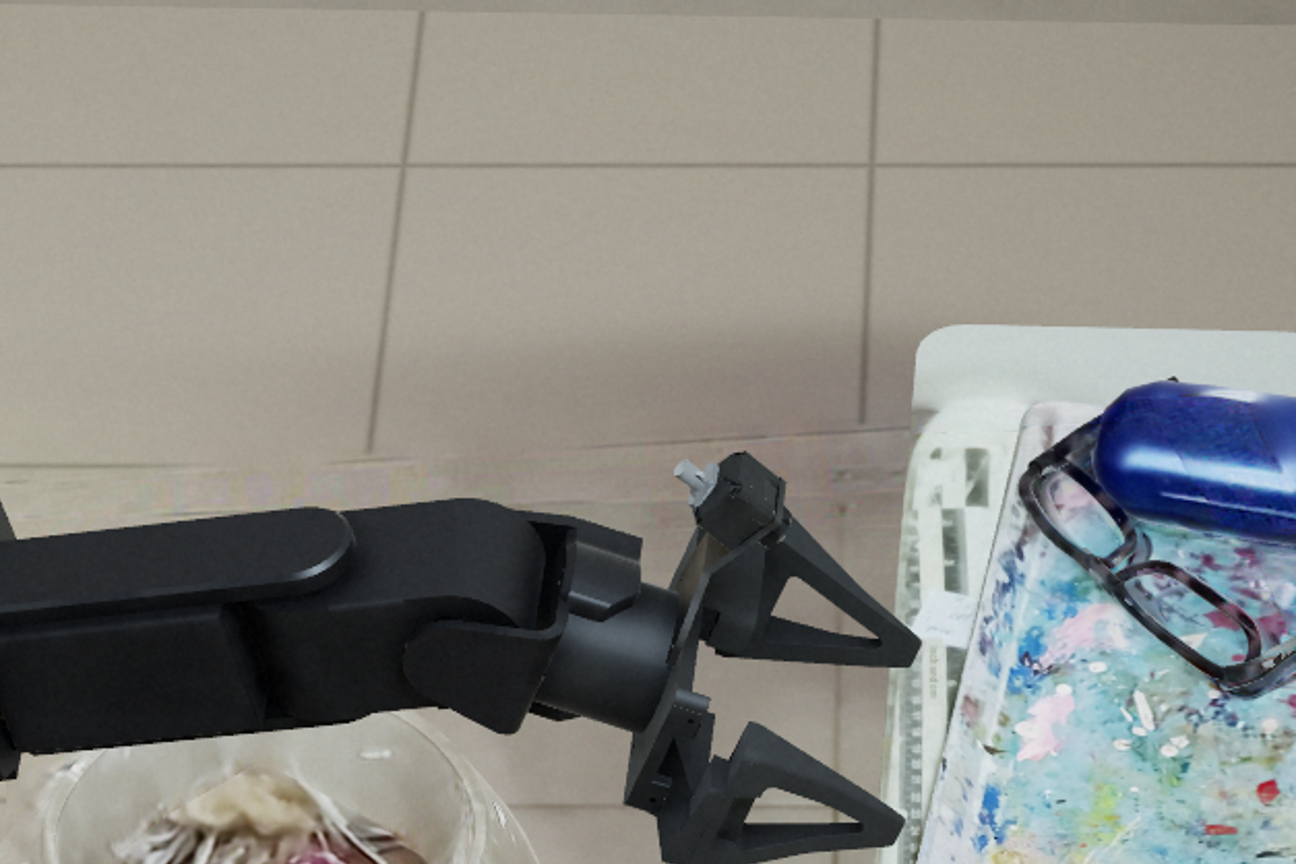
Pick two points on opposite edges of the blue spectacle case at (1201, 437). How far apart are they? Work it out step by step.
Real size ≈ 6.2 cm
Endpoints: (1188, 530), (1209, 384)
Apparent size = √((1209 - 1188)² + (530 - 384)²) = 148 px
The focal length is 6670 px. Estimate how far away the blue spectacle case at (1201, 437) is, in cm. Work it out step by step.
Depth = focal length × real size / apparent size = 6670 × 6.2 / 148 = 279.4 cm
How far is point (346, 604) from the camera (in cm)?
254.4
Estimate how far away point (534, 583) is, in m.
2.564
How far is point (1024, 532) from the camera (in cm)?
279.7
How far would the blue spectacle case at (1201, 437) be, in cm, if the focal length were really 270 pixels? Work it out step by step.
Depth = focal length × real size / apparent size = 270 × 6.2 / 148 = 11.3 cm
